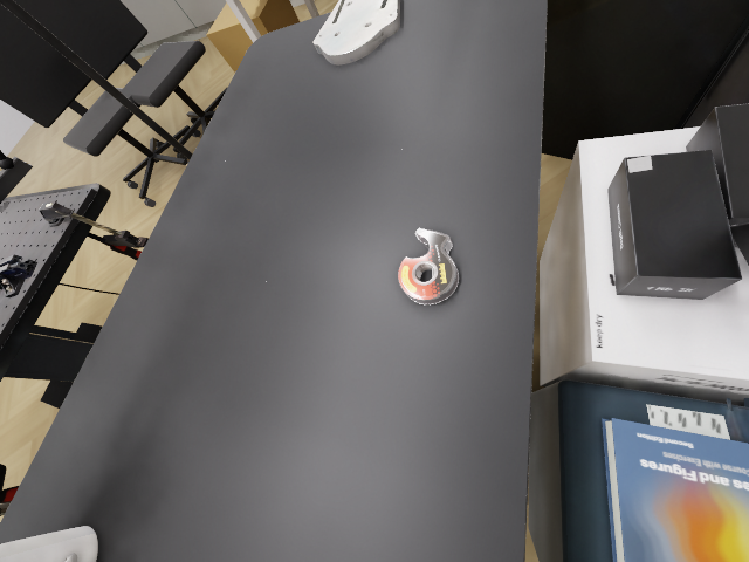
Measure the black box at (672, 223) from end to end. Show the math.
Real span ≈ 21.3 cm
Edge pixels: (667, 153), (679, 298)
Span in pixels = √((679 − 667)² + (298 − 153)²) = 145 px
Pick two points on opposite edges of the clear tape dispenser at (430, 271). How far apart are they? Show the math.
Real span ≈ 8.8 cm
Edge pixels: (416, 302), (447, 235)
Span in pixels = √((447 − 416)² + (302 − 235)²) = 74 px
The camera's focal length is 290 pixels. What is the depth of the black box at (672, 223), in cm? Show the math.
Distance = focal length × real span / span in pixels = 290 × 21.3 / 145 = 42.6 cm
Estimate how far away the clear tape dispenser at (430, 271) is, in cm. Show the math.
Distance = focal length × real span / span in pixels = 290 × 8.8 / 74 = 34.5 cm
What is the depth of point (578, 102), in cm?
95.4
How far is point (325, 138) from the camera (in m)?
0.52
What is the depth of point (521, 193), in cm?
35.3
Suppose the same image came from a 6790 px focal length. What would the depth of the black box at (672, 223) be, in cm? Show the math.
Distance = focal length × real span / span in pixels = 6790 × 21.3 / 145 = 997.4 cm
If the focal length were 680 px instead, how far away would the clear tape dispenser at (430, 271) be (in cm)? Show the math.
Distance = focal length × real span / span in pixels = 680 × 8.8 / 74 = 80.9 cm
